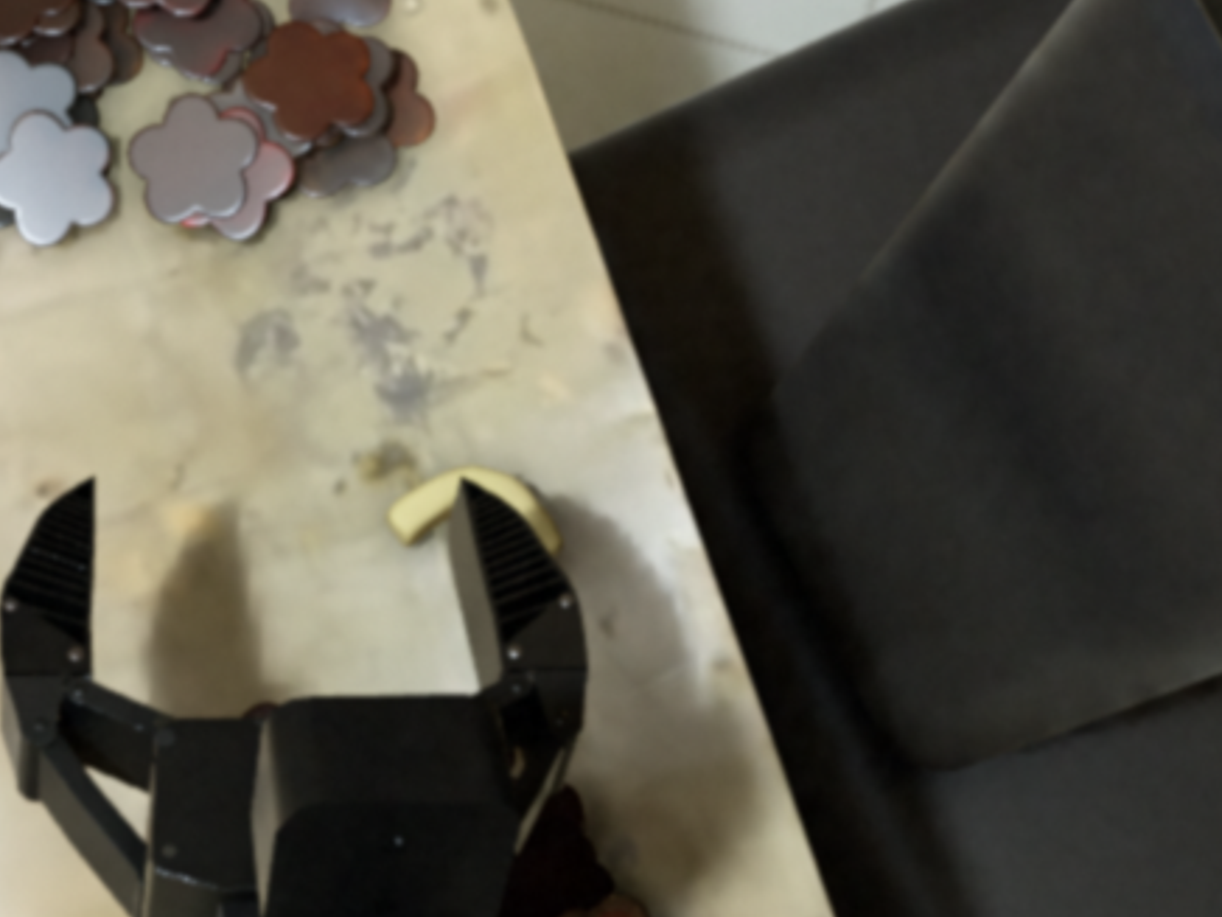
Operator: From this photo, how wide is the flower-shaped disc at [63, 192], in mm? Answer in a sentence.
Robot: The breadth of the flower-shaped disc at [63, 192] is about 38 mm.
